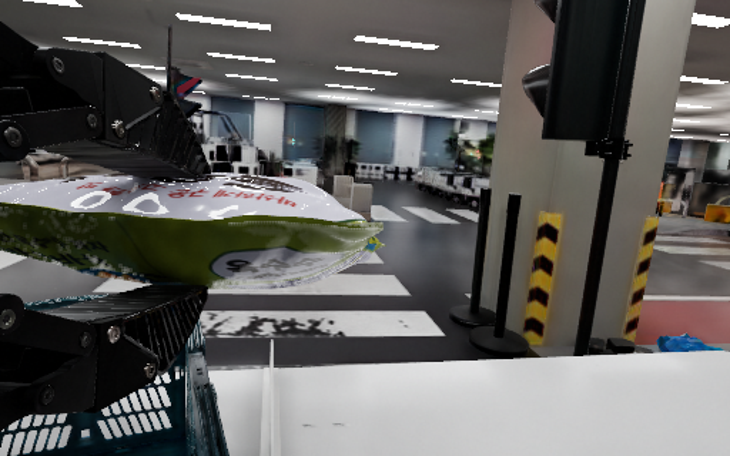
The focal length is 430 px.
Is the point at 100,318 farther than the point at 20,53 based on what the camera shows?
Yes

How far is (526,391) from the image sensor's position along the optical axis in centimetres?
62.0

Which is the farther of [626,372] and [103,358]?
[626,372]

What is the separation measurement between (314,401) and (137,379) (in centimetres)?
45.8

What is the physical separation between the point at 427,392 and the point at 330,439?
0.167 m

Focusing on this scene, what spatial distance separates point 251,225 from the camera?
5.30 inches

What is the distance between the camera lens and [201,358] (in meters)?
0.335

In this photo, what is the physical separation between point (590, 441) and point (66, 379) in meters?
0.576

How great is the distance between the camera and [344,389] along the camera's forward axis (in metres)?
0.591

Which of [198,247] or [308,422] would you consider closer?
[198,247]

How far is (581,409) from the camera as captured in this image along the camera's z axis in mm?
582

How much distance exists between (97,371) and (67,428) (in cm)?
47.5

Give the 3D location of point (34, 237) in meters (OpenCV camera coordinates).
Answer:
(-0.113, 0.003, 0.148)

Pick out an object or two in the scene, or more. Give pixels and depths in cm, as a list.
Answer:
- white divider strip (271, 411): 45.5 cm
- green snack bag (191, 248): 14.6 cm

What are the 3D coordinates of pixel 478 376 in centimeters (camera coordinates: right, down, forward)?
(17.0, 22.3, 65.1)

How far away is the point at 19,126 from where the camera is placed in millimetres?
90

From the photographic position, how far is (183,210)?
0.141 meters

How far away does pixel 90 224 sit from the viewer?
140 millimetres
